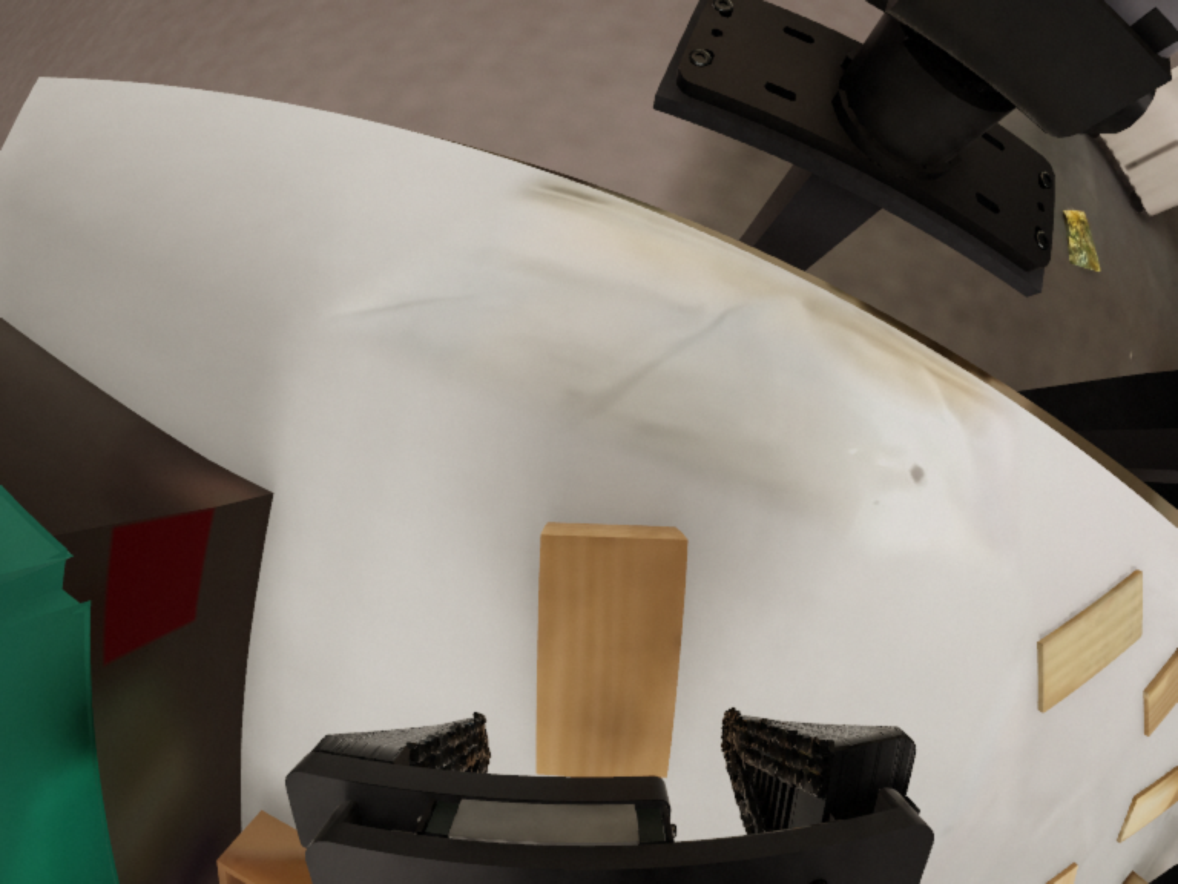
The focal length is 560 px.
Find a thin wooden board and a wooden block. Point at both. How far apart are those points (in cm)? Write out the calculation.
Thin wooden board: pixel (1071, 656), depth: about 21.2 cm
Wooden block: pixel (606, 649), depth: about 18.9 cm
Gap in the image plane: about 26.5 cm
Depth gap = 21.2 - 18.9 = 2.3 cm
Total distance = sqrt(gap in the image plane^2 + depth gap^2) = sqrt(26.5^2 + 2.3^2) = 26.6 cm
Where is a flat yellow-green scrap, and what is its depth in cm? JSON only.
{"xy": [1086, 252], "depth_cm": 93.4}
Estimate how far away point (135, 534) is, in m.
0.13
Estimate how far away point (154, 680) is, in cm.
14.8
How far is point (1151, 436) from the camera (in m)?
0.35
